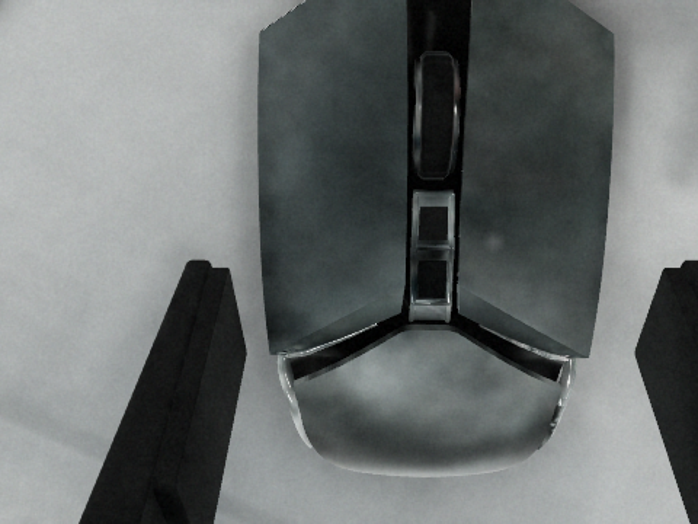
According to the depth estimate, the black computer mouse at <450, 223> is 12.0 cm from the camera.
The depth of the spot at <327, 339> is 13.8 cm.
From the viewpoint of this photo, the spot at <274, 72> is 12.1 cm away.
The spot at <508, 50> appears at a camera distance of 11.5 cm.
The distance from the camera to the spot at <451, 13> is 12.1 cm.
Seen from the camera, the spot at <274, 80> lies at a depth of 12.2 cm.
